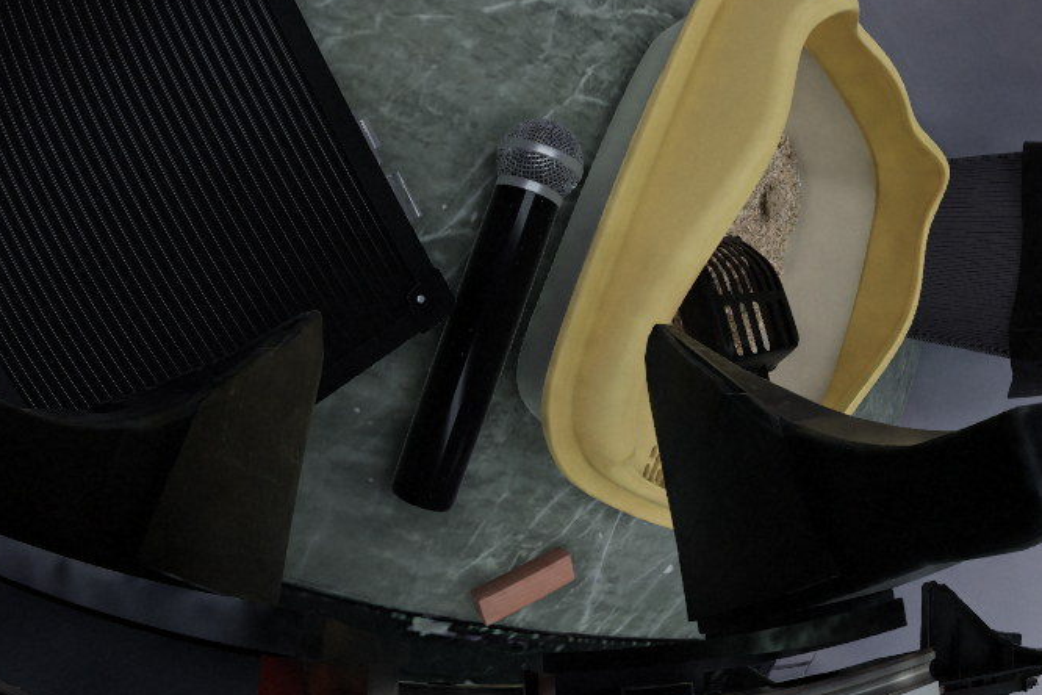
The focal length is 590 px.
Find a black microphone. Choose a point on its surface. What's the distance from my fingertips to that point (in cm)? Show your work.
Where the fingertips would meet: pixel (483, 316), depth ~ 14.5 cm
Black microphone: pixel (531, 171), depth ~ 31.4 cm
Ahead = object depth - fingertip depth = 31.4 - 14.5 = 16.9 cm
Right of the fingertips ~ 1.9 cm
Down from the fingertips ~ -6.7 cm
Total distance = sqrt(ahead**2 + right**2 + down**2) = sqrt(16.9**2 + 1.9**2 + (-6.7)**2) = 18.3 cm
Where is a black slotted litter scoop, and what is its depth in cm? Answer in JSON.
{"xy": [701, 309], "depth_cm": 37.0}
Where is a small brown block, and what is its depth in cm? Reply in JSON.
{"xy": [518, 584], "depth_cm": 36.2}
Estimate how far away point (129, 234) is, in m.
0.201
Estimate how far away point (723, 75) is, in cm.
29.2
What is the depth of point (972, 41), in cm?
51.6
